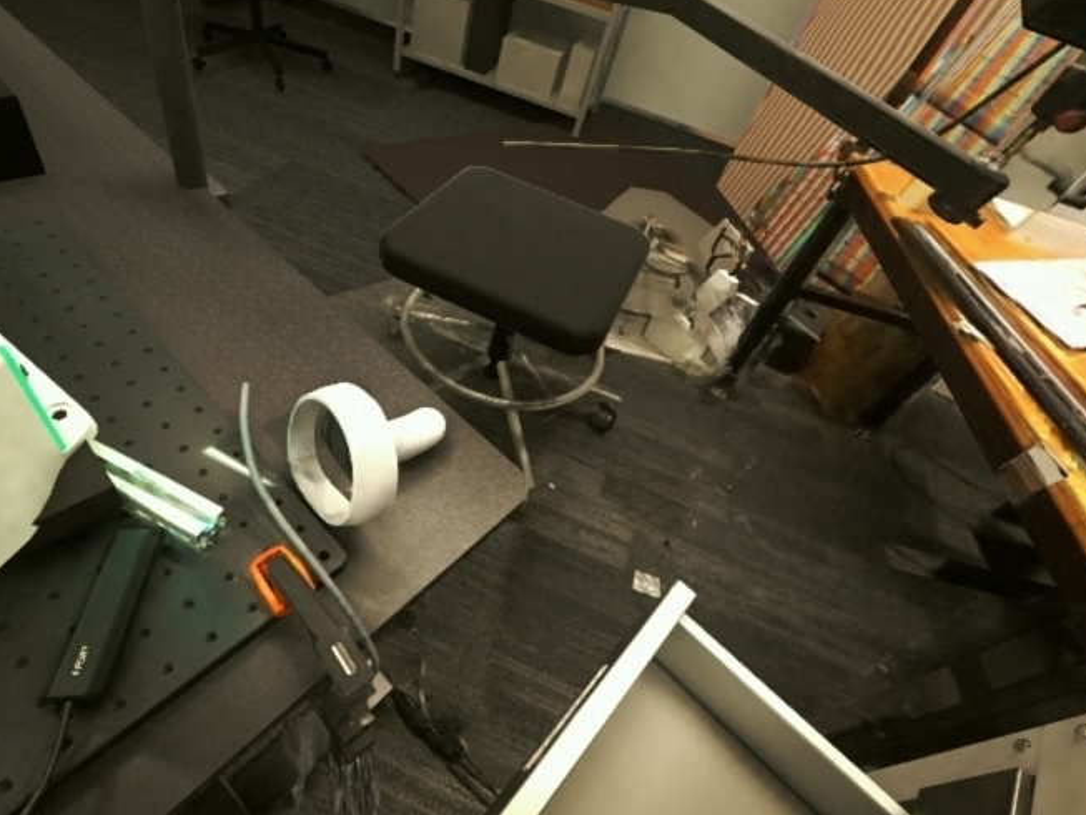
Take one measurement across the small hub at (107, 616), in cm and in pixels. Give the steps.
Actual size ~ 2.7 cm
Endpoints: (86, 607), (132, 627)
Apparent size = sqrt((132 - 86)**2 + (627 - 607)**2) = 50 px
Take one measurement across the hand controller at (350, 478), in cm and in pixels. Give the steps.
Actual size ~ 8.3 cm
Endpoints: (336, 525), (374, 400)
Apparent size = sqrt((374 - 336)**2 + (525 - 400)**2) = 131 px
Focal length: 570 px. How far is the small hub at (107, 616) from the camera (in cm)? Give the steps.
Depth = focal length * actual size / apparent size = 570 * 2.7 / 50 = 30.8 cm
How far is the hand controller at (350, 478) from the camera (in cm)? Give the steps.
Depth = focal length * actual size / apparent size = 570 * 8.3 / 131 = 36.1 cm
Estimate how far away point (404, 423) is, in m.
0.426
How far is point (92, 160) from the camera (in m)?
0.623
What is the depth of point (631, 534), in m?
1.348
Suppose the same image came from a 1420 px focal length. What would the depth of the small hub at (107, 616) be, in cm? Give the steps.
Depth = focal length * actual size / apparent size = 1420 * 2.7 / 50 = 76.7 cm
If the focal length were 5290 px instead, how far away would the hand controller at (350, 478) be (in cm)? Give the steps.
Depth = focal length * actual size / apparent size = 5290 * 8.3 / 131 = 335.2 cm
